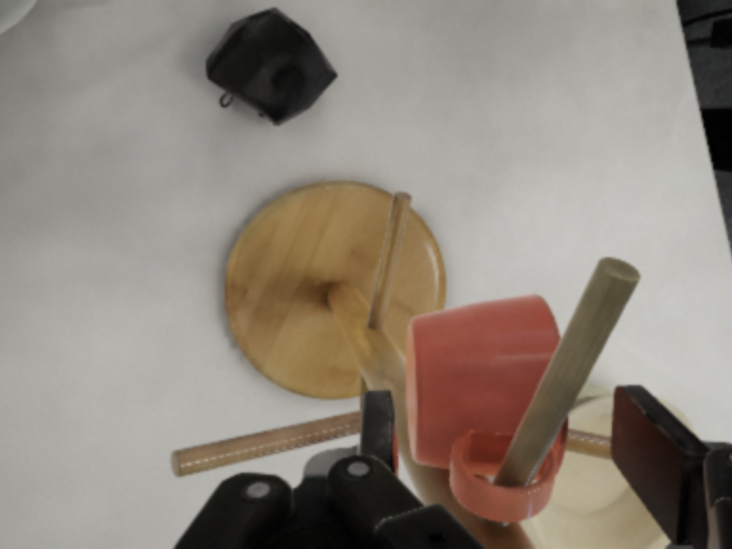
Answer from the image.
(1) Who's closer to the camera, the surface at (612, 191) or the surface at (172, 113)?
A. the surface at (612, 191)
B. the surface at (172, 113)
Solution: B
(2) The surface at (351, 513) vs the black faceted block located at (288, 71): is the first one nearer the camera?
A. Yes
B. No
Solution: A
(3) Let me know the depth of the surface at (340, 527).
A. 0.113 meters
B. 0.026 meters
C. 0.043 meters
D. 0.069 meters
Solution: A
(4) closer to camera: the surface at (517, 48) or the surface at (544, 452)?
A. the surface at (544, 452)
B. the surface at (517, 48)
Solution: A
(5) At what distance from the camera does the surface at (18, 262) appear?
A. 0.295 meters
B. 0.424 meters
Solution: B
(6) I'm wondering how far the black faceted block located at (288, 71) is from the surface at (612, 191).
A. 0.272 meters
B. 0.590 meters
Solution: A
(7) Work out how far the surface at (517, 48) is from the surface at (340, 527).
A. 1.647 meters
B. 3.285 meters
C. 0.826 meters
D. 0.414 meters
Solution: D
